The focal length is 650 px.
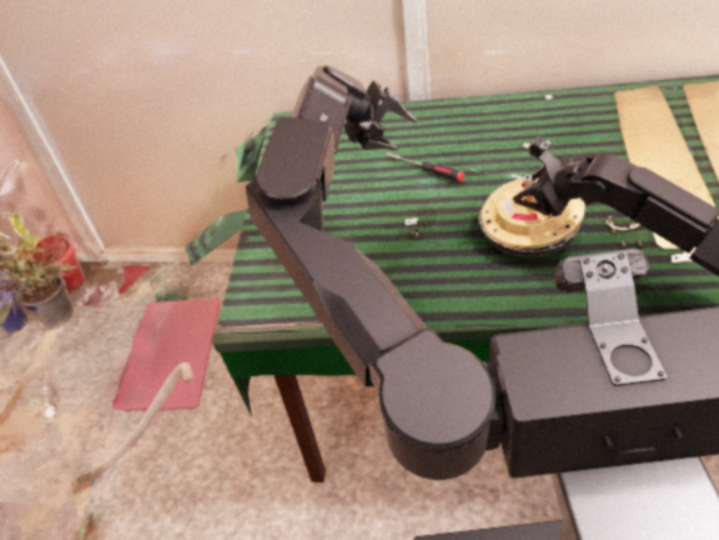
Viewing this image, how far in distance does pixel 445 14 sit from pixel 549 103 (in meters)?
0.354

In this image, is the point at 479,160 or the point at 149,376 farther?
the point at 149,376

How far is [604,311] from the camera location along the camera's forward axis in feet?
2.310

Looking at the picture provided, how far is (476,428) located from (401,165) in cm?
100.7

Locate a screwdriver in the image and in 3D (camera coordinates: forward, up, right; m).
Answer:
[448, 174], at (1.491, 0.218, 0.203)

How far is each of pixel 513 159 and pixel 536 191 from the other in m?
0.368

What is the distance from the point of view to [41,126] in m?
2.104

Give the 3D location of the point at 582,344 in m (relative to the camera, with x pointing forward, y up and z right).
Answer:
(0.694, -0.078, 0.235)

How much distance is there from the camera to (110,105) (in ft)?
6.603

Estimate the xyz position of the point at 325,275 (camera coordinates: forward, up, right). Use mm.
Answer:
(793, -7, -42)

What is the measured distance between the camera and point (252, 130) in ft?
6.621

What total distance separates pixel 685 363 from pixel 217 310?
179.9 cm

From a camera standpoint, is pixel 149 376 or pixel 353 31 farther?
pixel 149 376

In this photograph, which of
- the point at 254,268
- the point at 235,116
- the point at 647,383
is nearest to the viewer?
the point at 647,383

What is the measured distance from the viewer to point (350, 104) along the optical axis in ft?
3.678

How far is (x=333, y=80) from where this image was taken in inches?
43.12

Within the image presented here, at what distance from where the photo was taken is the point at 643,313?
117.9cm

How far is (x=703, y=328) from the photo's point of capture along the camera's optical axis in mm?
691
